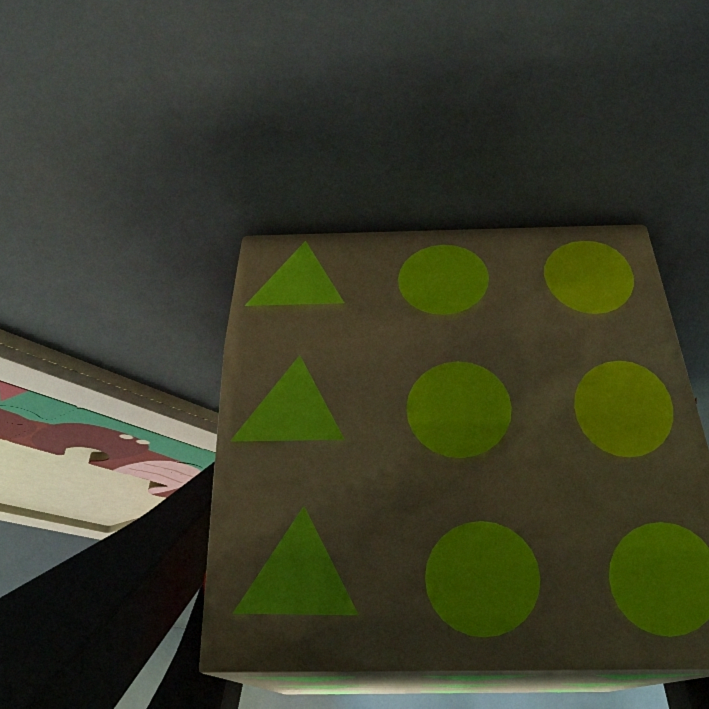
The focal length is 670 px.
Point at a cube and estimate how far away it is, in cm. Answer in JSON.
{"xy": [466, 486], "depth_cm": 7.5}
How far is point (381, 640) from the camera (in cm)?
6.8
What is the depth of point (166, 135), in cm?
7.9
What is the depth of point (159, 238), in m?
0.096
